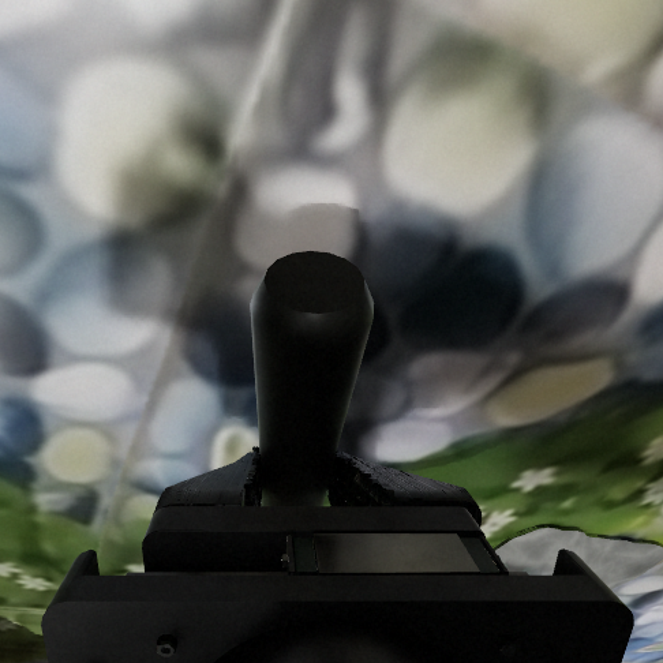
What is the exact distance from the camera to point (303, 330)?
10.1 centimetres

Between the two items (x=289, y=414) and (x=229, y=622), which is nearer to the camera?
(x=229, y=622)

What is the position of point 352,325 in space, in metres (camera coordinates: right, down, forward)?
(0.004, 0.000, 0.104)

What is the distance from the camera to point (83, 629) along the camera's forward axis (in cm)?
6.6

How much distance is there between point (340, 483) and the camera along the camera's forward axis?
15.1 cm

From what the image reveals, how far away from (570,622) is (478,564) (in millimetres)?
16

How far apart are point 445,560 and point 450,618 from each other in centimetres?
1.0

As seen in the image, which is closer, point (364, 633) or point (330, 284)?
point (364, 633)

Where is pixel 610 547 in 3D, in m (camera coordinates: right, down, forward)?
(0.200, 0.163, 0.350)

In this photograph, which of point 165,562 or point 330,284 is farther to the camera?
point 330,284

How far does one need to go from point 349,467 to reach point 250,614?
72mm

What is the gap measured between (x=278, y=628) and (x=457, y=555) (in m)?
0.04

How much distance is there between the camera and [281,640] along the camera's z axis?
6.9cm

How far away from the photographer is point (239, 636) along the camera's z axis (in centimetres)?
7.1

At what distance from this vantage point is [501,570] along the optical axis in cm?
8.4

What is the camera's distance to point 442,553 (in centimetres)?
8.6

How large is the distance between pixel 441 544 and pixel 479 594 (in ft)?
0.04

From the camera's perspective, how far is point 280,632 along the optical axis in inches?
2.77

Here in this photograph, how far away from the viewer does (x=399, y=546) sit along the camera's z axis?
86 mm

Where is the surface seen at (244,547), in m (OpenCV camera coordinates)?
(-0.018, 0.045, 0.086)

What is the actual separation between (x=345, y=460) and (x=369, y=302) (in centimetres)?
6.2
